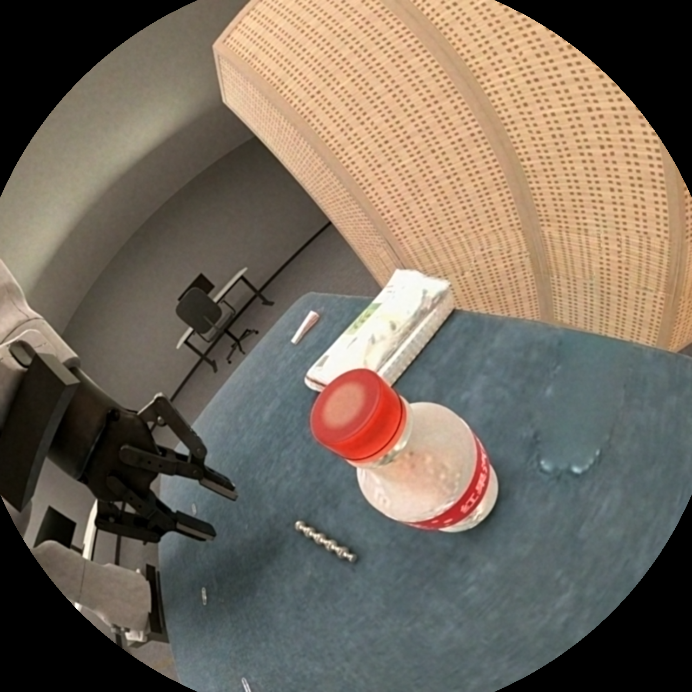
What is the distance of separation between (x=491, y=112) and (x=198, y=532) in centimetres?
97.5

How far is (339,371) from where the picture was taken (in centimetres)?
30.7

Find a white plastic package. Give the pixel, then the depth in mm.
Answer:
(381, 330), 306 mm

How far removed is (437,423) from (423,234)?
87.7 cm

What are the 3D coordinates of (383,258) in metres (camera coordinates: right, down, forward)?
(0.167, -0.387, 1.099)

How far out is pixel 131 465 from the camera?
4.93 inches

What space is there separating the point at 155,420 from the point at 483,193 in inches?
35.99

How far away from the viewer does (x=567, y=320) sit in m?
0.780

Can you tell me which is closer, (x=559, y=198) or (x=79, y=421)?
(x=79, y=421)

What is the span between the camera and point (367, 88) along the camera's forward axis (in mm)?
481

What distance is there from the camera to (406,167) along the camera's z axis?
660 mm

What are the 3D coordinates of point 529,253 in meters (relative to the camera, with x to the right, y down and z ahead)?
(0.644, -0.325, 0.711)

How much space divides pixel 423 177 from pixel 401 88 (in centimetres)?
29.7

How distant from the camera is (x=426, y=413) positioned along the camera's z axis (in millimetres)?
106

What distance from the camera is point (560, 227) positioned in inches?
21.36

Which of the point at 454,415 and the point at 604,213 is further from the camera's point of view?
the point at 604,213

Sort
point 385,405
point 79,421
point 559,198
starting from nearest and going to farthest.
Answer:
point 385,405 < point 79,421 < point 559,198

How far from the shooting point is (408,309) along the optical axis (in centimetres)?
30.1
